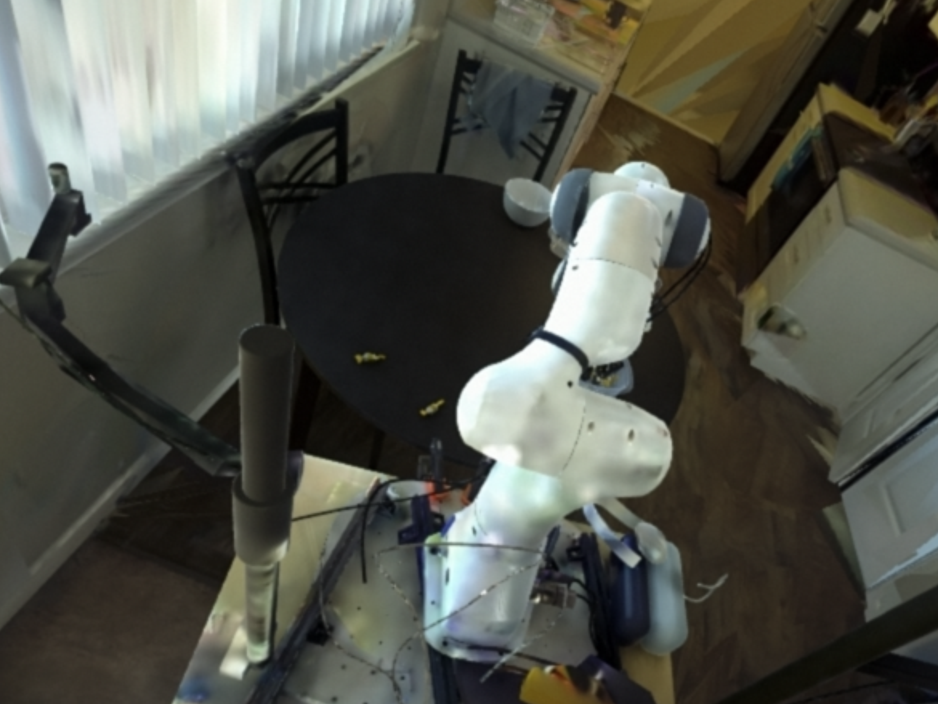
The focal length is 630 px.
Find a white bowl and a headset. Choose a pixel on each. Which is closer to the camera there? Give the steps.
White bowl: at (526, 204), depth ≈ 191.8 cm
Headset: at (632, 565), depth ≈ 97.1 cm
Comparison: 97.1 < 191.8
Answer: headset
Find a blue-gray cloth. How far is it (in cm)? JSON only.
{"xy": [512, 101], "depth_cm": 235.5}
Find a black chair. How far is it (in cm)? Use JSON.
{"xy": [340, 132], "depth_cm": 171.7}
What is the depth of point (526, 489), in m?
0.774
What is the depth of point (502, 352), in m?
1.482
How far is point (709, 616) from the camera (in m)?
2.105
